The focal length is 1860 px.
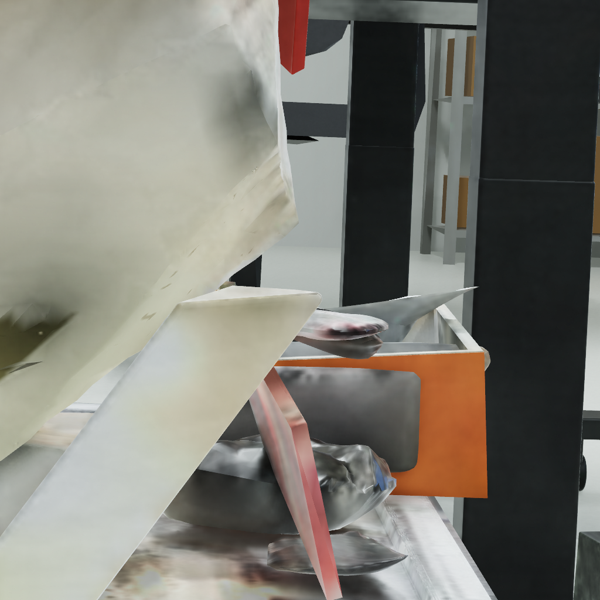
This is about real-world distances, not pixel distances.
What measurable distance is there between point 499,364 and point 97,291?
0.754 meters

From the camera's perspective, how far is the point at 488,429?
1.299 m

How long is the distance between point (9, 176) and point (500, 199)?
2.517 ft

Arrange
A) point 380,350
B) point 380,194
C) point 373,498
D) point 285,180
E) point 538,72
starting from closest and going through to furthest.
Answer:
point 285,180
point 373,498
point 380,350
point 538,72
point 380,194

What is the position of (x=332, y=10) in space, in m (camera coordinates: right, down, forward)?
(0.032, -0.289, 1.858)

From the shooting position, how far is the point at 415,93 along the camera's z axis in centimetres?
228.0

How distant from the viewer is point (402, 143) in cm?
228.5

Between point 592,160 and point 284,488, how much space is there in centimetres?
69.3

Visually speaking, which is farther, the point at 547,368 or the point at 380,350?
the point at 547,368

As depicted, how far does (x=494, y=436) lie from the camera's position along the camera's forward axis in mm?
1300

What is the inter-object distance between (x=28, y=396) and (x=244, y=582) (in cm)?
10.4

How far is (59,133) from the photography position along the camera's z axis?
1.786ft

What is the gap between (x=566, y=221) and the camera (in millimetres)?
1287

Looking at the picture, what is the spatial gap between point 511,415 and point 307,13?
0.718 m

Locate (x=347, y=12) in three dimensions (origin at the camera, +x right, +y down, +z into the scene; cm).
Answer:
(4.9, -29.2, 189.3)

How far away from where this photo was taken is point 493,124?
4.191 ft

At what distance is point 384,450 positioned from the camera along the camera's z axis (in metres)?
0.741

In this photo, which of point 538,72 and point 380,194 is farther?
point 380,194

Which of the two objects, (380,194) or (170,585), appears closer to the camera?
(170,585)

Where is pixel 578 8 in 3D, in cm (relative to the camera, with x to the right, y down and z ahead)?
(19.0, -19.9, 127.3)

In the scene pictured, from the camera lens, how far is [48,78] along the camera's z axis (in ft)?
1.785

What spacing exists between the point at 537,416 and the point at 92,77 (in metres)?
0.806

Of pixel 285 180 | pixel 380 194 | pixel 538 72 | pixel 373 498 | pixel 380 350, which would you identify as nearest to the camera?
pixel 285 180
